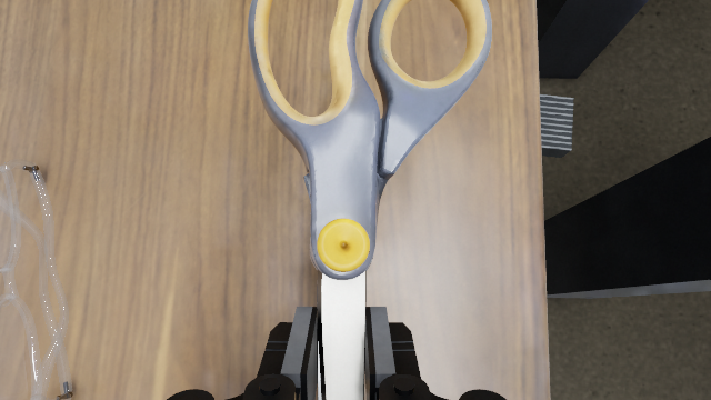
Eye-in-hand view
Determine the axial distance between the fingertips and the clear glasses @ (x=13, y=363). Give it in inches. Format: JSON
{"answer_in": 3.6}
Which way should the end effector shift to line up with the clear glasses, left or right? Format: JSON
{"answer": "left"}
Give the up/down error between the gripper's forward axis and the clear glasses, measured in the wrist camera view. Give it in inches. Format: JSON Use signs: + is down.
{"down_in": 2.8}
